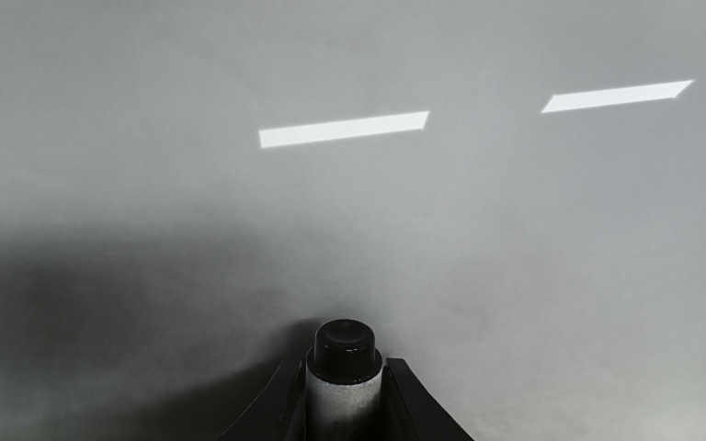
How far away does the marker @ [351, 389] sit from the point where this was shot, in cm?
9.6 cm.

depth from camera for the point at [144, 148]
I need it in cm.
9.9 cm.

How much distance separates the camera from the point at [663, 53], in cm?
11.7 cm.

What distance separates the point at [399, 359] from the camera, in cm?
11.5 cm.

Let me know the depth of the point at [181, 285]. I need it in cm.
11.0 cm.

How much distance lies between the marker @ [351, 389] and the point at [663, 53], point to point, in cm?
10.8 cm.

